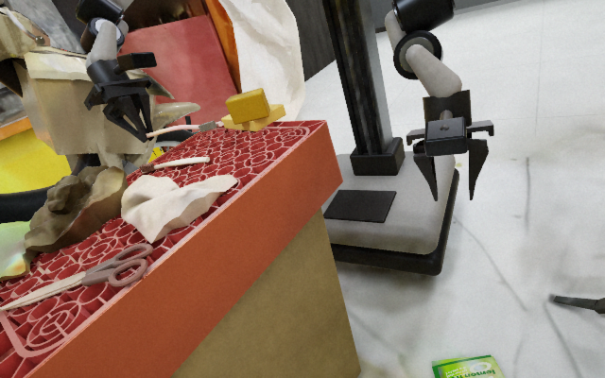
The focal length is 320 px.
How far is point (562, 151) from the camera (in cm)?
125.7
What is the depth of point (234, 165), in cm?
47.5
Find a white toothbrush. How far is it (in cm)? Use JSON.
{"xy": [188, 161], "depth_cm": 51.8}
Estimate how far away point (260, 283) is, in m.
0.49
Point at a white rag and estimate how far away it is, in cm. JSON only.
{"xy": [160, 210], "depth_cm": 37.3}
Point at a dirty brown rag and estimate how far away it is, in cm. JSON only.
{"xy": [59, 228], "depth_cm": 40.2}
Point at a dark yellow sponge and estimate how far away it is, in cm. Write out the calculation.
Pixel: (245, 103)
Opposite edges: (229, 112), (267, 101)
Apparent span = √((267 − 229)² + (112 − 101)²) = 40 px
Physical span ≈ 6.9 cm
Distance from the camera = focal length × physical span / apparent span = 320 × 6.9 / 40 = 55.2 cm
